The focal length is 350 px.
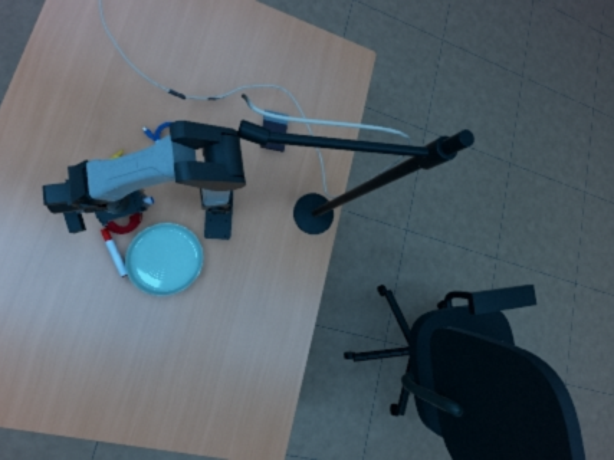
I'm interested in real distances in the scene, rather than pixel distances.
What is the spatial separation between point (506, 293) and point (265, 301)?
2.774 ft

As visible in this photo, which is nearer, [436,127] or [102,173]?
[102,173]

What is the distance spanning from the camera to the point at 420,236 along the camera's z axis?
1.984 metres

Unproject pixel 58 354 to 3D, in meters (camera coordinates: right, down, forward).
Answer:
(-0.578, 0.288, 0.794)

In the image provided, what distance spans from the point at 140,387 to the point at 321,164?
29.18 inches

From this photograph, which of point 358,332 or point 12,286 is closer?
point 12,286

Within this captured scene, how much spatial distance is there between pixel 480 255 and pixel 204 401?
176.3cm

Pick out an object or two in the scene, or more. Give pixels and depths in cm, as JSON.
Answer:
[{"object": "turquoise dish", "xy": [153, 250], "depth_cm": 87.5}]

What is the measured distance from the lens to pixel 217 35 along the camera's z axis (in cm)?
99.6

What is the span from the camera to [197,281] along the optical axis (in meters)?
0.905

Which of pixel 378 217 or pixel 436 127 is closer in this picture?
pixel 378 217

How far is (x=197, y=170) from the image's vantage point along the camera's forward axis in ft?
1.684

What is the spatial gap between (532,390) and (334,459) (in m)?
1.210

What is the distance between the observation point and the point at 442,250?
2014 mm

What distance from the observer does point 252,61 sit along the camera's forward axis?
1.018 meters

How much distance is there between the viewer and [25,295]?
2.582 ft

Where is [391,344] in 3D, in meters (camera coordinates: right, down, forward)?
(0.434, 0.589, 1.859)

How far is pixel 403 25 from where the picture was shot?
2.112m
